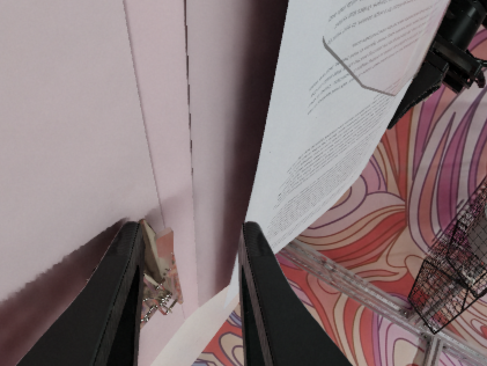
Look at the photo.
### From the fingertips, how far forward (along the gripper axis) is the white printed paper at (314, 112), in millimeters?
63 mm

### Would lining up on the white printed paper mean heading right? Write 1 for yes and 0 for no.
1

### Is the spot at (302, 65) less than 81 mm from the gripper's fingertips? Write 1 for yes and 0 for no.
1

